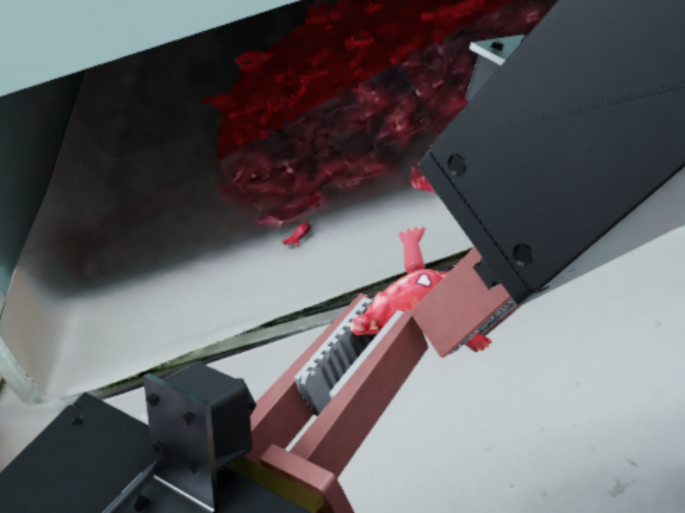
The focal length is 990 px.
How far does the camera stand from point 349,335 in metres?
0.346

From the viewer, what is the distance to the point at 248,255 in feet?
2.208

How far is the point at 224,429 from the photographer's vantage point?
28.4cm

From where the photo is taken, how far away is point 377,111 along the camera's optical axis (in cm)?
70.4

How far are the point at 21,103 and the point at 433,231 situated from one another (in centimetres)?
33.0

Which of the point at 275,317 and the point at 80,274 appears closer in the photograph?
the point at 275,317

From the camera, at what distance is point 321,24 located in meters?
0.822

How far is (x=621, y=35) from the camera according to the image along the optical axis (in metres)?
0.196

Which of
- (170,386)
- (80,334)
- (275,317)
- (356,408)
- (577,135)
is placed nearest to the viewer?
(577,135)

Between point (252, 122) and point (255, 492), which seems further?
point (252, 122)

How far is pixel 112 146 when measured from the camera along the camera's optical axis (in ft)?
2.754

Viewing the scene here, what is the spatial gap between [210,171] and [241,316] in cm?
18.5

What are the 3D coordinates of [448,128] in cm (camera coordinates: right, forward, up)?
(2.5, 23.2, 3.0)

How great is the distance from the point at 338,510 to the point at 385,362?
57 mm

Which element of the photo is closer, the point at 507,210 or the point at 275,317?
the point at 507,210

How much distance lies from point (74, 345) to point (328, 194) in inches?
7.88

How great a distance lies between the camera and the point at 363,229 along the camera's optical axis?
0.654 metres

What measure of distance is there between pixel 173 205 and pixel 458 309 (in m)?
0.465

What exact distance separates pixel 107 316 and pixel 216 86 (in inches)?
10.89

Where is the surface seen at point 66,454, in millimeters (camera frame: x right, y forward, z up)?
(-89, 322, -64)

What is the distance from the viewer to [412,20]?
0.751m

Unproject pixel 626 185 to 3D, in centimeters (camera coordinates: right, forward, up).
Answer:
(5.9, 20.4, 1.5)

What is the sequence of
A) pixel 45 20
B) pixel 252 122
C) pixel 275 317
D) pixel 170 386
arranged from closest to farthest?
1. pixel 170 386
2. pixel 45 20
3. pixel 275 317
4. pixel 252 122
